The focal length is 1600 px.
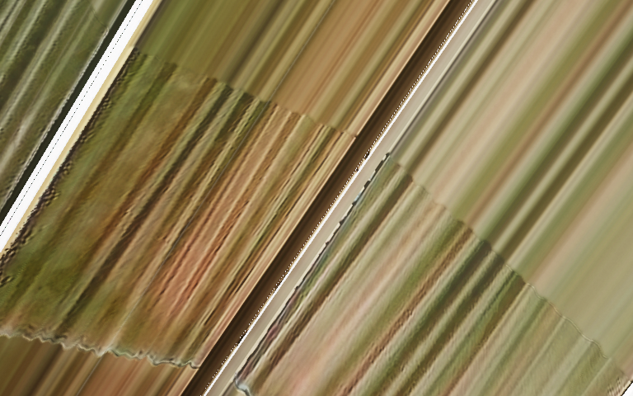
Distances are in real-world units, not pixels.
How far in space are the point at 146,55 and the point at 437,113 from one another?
528mm

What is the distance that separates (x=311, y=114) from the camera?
2881 mm

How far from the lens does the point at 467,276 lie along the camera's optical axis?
2879mm

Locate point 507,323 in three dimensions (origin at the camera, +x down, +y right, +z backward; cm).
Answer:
(22.5, 34.2, -286.8)

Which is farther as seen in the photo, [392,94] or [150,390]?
[150,390]

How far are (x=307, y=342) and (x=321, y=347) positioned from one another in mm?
28

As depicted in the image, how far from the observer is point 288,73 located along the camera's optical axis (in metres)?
2.857

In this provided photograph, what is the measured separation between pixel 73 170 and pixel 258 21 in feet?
1.443

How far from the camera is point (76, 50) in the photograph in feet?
9.437

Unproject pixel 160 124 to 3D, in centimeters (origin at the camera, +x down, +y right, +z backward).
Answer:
(-13.3, -28.2, -288.9)

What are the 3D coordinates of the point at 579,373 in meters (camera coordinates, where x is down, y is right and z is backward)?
(0.311, 0.466, -2.840)

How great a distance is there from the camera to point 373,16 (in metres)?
2.819

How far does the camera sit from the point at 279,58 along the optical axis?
2845 millimetres

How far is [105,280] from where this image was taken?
2.996m

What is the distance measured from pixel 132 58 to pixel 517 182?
0.717 m

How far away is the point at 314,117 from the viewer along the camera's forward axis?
9.450 ft

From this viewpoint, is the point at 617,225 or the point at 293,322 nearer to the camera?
the point at 617,225

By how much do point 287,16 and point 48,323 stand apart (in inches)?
29.61

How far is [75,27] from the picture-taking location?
2882 mm

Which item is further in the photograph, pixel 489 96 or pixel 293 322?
pixel 293 322

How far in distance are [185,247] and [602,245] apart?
0.765 m
